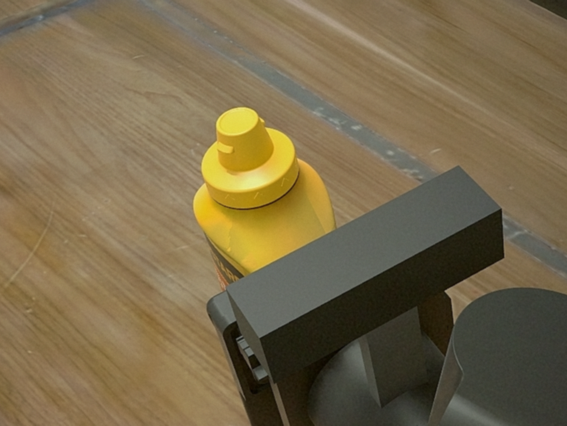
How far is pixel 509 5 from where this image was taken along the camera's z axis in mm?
1003

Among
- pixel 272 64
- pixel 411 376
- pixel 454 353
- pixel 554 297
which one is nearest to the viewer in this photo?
pixel 454 353

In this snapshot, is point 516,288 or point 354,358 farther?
point 354,358

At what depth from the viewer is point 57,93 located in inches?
33.73

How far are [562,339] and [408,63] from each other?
60.6 centimetres

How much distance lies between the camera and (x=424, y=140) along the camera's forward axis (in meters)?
0.84

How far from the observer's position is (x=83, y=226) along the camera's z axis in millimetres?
745

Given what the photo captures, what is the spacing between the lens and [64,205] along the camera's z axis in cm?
76.0

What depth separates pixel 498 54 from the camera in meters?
0.94

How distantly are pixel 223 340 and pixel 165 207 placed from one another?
0.35 m

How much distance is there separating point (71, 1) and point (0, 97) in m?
0.15

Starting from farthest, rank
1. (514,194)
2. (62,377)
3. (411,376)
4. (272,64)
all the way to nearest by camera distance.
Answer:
(272,64)
(514,194)
(62,377)
(411,376)

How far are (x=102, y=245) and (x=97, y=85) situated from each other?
0.18 metres

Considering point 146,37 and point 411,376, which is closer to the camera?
point 411,376

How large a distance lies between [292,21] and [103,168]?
0.827ft

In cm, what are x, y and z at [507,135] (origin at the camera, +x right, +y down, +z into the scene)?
(17.1, -5.9, 85.3)

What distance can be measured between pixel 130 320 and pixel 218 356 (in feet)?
0.20

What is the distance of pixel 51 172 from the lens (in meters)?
0.79

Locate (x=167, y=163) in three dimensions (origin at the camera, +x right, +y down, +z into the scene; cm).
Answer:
(-8.3, -3.6, 80.1)

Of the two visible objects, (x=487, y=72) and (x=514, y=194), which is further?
(x=487, y=72)

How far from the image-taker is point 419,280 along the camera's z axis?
0.37 meters

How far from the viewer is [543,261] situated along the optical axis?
748 mm

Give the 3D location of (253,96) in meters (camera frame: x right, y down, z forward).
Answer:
(-0.023, -0.090, 0.870)
